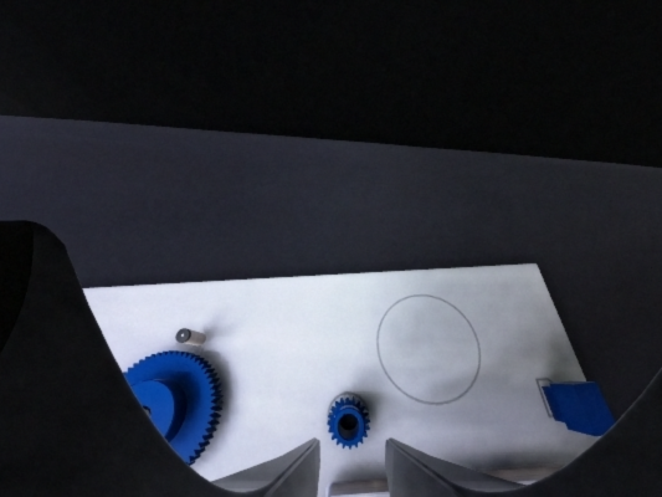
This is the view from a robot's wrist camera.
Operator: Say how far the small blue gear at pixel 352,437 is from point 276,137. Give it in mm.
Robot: 245 millimeters
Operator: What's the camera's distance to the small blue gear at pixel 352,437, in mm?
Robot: 120 millimeters
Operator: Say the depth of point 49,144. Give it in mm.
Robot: 259 millimeters
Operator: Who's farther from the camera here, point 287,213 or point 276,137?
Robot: point 276,137
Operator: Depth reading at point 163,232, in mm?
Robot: 207 millimeters
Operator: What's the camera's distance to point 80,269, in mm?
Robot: 197 millimeters
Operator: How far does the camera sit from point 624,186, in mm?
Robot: 202 millimeters
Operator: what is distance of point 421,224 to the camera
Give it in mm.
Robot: 197 millimeters
